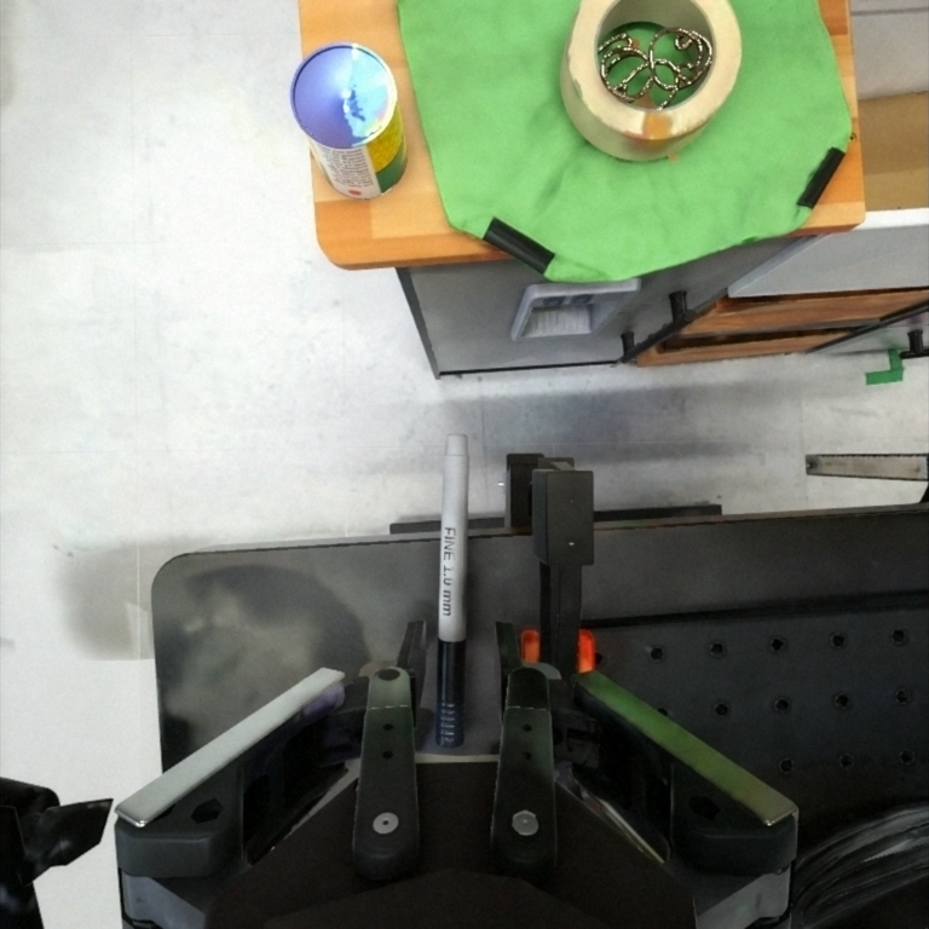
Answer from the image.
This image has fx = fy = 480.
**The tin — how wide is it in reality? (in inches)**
2.4 inches

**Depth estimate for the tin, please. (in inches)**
11.4 inches

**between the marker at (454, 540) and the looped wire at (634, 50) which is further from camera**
the looped wire

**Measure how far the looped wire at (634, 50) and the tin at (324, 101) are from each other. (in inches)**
7.9 inches

